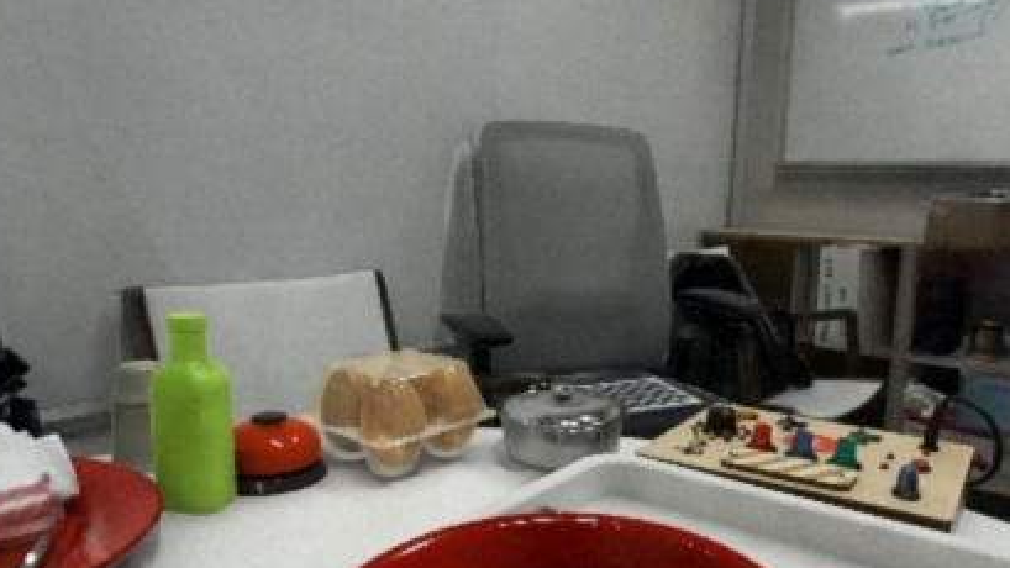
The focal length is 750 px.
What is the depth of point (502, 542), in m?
0.309
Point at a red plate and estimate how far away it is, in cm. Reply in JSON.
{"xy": [97, 532], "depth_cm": 39.3}
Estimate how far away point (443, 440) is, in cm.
54.5
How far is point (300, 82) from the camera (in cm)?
134.3
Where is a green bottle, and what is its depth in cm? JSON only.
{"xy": [179, 391], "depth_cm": 43.7}
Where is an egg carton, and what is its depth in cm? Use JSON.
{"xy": [366, 403], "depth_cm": 50.2}
